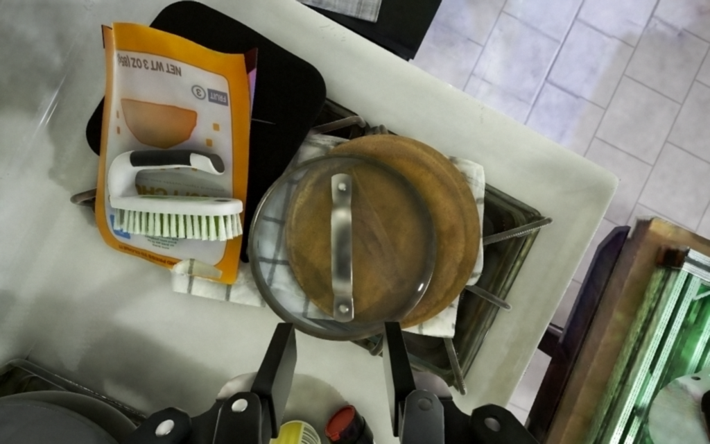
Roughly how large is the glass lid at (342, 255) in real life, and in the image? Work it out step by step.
Actual span ~ 16.5 cm
Edges: (342, 153), (342, 341)
Span in pixels = 341 - 153 = 188 px
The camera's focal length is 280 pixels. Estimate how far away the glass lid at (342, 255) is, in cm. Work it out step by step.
Depth = focal length * actual span / span in pixels = 280 * 16.5 / 188 = 24.6 cm
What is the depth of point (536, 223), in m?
0.280
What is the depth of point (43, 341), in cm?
29.3
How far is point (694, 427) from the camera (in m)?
0.394
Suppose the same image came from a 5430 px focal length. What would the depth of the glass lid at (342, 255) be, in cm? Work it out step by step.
Depth = focal length * actual span / span in pixels = 5430 * 16.5 / 188 = 476.6 cm
